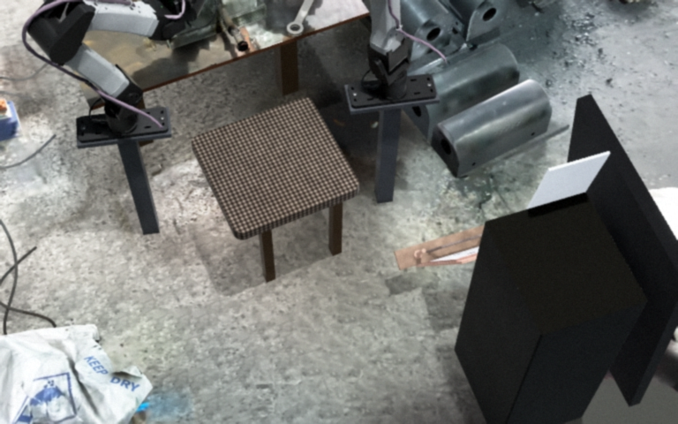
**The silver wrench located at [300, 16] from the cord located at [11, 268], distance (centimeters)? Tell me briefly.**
approx 97 centimeters

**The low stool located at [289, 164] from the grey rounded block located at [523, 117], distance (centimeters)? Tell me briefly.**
approx 72 centimeters

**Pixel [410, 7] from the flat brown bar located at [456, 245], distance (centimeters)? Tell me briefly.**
approx 74 centimeters

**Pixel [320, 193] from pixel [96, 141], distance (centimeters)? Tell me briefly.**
approx 52 centimeters

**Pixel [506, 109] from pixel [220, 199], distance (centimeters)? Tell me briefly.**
approx 85 centimeters

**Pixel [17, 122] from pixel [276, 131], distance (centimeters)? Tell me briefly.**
approx 80 centimeters

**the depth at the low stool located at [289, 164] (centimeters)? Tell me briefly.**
Roughly 236 centimeters from the viewpoint.

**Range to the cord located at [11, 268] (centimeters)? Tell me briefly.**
It's about 256 centimeters away.

